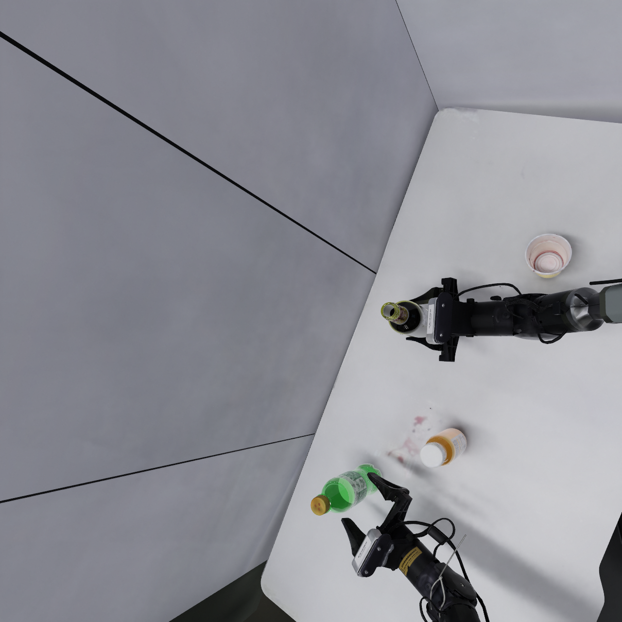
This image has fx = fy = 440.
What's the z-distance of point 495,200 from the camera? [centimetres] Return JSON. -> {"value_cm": 90.4}
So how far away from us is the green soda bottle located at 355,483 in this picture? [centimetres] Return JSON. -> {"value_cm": 82.2}
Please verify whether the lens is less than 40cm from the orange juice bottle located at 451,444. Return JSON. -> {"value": false}
